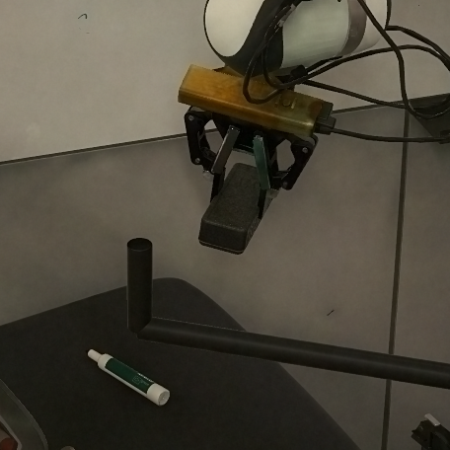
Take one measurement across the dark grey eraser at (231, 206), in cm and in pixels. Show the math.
Physical size ≈ 5.5 cm
Edges: (214, 197), (259, 222)
Size in pixels = √((259 − 214)² + (222 − 197)²) = 51 px
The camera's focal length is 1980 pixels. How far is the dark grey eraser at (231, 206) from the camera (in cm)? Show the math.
Distance = focal length × physical size ÷ size in pixels = 1980 × 5.5 ÷ 51 = 213.5 cm
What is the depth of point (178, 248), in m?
2.324
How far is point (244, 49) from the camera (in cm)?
179.1
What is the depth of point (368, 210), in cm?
238.9
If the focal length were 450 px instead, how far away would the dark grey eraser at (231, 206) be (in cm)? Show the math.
Distance = focal length × physical size ÷ size in pixels = 450 × 5.5 ÷ 51 = 48.5 cm
